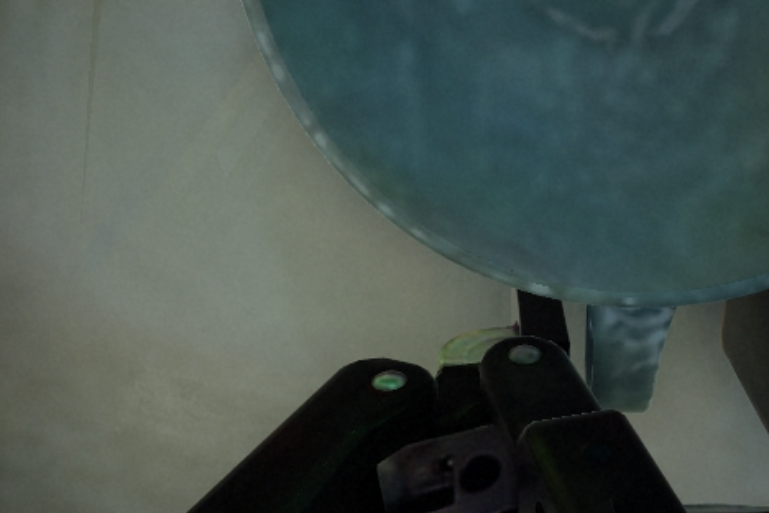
Does the hand have to go higher or lower in its camera image to point at point <603, 20>?
(a) down
(b) up
Answer: b
Give the horizontal offset in the image from the fingertips to point <603, 20>.
Answer: left by 0.8 cm
image from the wrist: is it up or down to get on point <625, 12>
(a) up
(b) down
Answer: a
